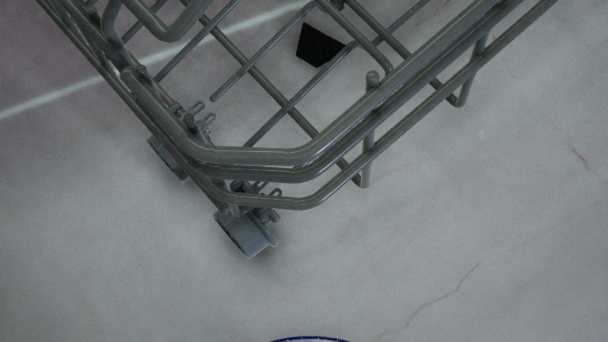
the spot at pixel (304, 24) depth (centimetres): 46.2
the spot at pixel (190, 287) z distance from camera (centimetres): 42.3
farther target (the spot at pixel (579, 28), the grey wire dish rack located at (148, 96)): spot at pixel (579, 28)
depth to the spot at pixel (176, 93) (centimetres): 45.7
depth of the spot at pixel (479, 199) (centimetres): 42.7
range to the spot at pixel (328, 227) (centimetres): 42.8
